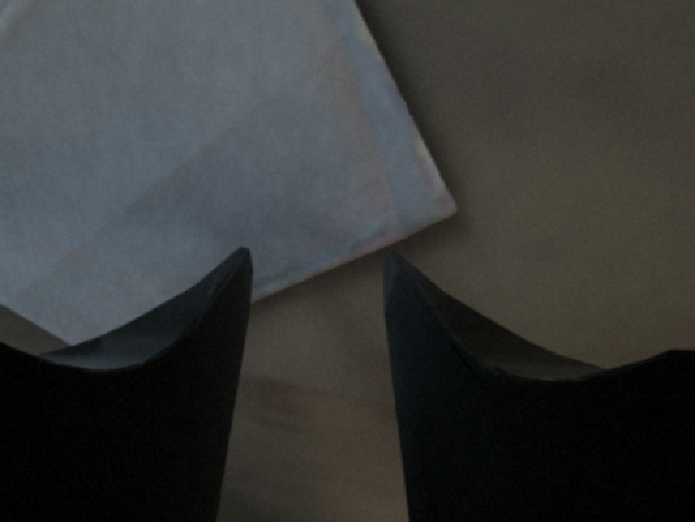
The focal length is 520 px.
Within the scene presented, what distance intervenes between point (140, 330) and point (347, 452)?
224 millimetres

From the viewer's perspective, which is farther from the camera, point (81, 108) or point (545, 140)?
point (545, 140)

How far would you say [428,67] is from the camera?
137 millimetres

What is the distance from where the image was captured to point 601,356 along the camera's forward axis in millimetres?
226

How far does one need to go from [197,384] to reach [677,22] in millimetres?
140

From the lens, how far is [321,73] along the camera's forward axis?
12.2 centimetres

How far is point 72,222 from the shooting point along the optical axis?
0.507ft

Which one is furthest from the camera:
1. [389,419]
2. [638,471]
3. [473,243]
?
[389,419]

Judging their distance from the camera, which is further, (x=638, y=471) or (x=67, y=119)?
(x=67, y=119)

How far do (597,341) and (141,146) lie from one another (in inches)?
7.42

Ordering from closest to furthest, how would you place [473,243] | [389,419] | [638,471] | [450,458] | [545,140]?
1. [638,471]
2. [450,458]
3. [545,140]
4. [473,243]
5. [389,419]

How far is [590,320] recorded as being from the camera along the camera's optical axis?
0.685 ft

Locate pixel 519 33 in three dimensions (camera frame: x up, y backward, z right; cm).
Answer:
(5.7, -13.1, 4.3)

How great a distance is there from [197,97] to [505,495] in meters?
0.109

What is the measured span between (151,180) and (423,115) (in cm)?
7.8

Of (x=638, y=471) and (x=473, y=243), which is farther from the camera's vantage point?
(x=473, y=243)

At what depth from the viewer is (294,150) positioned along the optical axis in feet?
0.448

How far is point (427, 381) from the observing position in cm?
10.1

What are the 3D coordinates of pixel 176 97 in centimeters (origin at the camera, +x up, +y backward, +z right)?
(4.0, -12.8, -4.2)

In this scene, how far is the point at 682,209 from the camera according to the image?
171 mm

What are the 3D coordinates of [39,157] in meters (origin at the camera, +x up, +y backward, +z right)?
(0.028, -0.140, -0.084)

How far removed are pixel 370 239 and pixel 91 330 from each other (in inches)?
4.50

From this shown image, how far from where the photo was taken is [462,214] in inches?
6.73
